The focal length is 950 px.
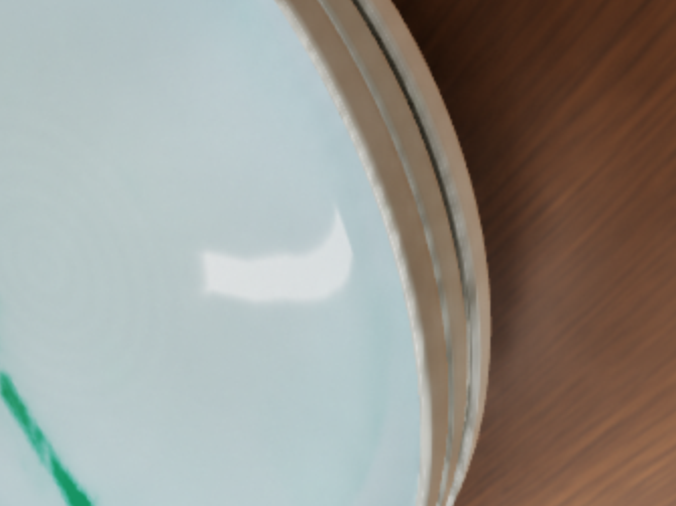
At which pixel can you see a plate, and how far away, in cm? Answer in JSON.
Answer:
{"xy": [372, 75], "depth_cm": 12.6}

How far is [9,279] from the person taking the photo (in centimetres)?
19.8

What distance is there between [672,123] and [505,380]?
5.9 centimetres

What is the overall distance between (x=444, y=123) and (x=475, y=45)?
0.83 inches

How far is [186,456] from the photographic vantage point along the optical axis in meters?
0.188

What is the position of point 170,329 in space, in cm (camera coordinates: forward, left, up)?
(17.8, 3.0, -1.4)

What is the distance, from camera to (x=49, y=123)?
0.576ft

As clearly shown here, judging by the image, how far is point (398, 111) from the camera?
12.9 centimetres

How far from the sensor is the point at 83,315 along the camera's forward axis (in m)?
0.190

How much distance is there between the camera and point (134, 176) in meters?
0.169

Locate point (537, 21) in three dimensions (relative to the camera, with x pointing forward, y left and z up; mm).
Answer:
(146, -31, 37)

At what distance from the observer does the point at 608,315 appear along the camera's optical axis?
158mm

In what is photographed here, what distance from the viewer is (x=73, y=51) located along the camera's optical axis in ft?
0.545

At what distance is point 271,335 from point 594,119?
0.214 ft

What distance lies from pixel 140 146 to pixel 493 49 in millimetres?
61
